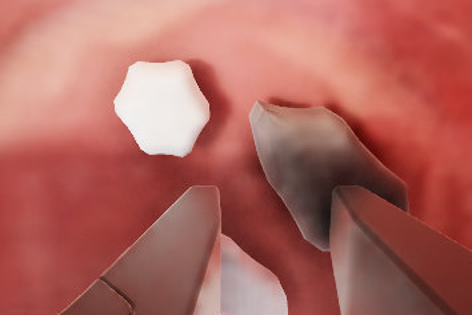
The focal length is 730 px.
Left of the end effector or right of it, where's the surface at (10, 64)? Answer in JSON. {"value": "left"}
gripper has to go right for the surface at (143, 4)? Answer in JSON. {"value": false}
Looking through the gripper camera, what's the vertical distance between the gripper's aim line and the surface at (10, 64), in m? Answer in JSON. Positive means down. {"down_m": -0.022}
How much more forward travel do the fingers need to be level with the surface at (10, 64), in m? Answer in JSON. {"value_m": 0.008}
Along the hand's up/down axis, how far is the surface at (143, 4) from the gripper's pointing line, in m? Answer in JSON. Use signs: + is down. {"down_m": -0.030}
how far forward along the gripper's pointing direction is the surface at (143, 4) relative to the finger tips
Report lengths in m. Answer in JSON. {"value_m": 0.011}
